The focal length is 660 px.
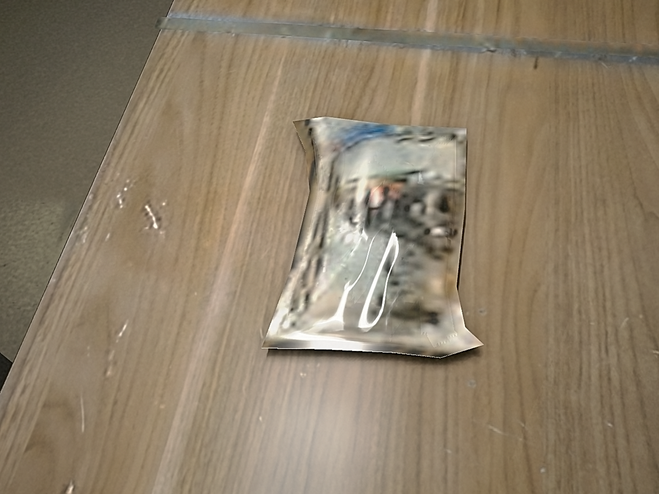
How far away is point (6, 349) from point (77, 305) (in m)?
1.103

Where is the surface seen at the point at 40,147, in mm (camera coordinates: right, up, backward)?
(-728, 251, -1663)

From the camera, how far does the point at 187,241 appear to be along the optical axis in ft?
1.411

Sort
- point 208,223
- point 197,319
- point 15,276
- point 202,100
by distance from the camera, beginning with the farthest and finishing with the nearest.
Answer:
point 15,276 → point 202,100 → point 208,223 → point 197,319

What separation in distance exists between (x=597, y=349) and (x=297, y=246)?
0.185m

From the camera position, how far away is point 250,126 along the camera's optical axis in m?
0.480

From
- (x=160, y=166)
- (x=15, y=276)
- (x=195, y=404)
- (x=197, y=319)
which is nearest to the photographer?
(x=195, y=404)

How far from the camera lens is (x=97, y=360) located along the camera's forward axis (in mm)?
390

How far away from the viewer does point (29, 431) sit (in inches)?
14.54

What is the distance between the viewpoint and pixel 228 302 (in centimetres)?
40.4

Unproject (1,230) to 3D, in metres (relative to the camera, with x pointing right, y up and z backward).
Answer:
(-0.761, 0.039, -1.534)

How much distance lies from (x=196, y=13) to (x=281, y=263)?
10.17 inches

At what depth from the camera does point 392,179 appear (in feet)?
1.384

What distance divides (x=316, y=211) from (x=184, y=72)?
0.180 meters

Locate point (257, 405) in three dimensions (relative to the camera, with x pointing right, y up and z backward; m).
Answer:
(-0.040, -0.089, -0.369)

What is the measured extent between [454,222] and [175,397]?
7.77 inches

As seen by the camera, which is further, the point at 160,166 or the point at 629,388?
the point at 160,166

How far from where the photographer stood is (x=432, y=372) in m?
0.372

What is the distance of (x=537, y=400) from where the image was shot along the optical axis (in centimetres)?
36.0

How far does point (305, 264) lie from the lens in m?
0.402

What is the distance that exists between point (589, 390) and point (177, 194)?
28.6 cm

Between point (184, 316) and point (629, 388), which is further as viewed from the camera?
point (184, 316)
